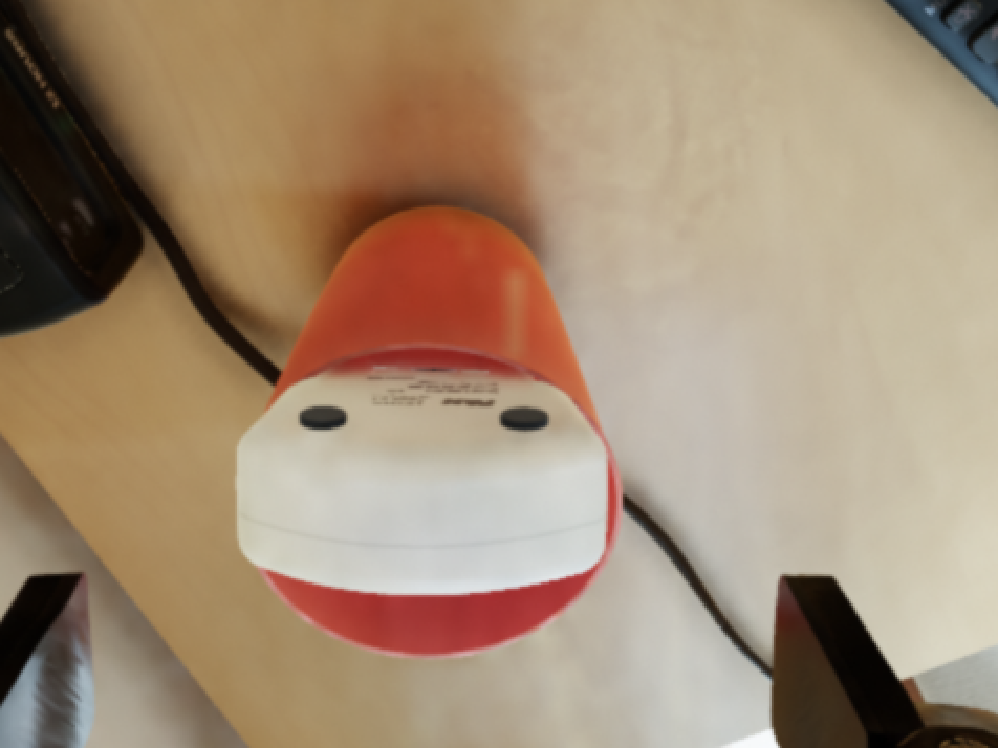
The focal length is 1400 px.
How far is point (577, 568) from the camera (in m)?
0.232
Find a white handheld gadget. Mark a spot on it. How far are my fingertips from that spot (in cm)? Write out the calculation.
Where the fingertips would meet: pixel (431, 595), depth ~ 18.9 cm
White handheld gadget: pixel (506, 514), depth ~ 22.4 cm
Forward = object depth - fingertip depth = 22.4 - 18.9 = 3.5 cm
Right of the fingertips ~ 1.1 cm
Down from the fingertips ~ -0.4 cm
Distance = sqrt(forward**2 + right**2 + down**2) = sqrt(3.5**2 + 1.1**2 + (-0.4)**2) = 3.7 cm
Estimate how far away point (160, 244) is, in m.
0.341
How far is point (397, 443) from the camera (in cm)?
22.6
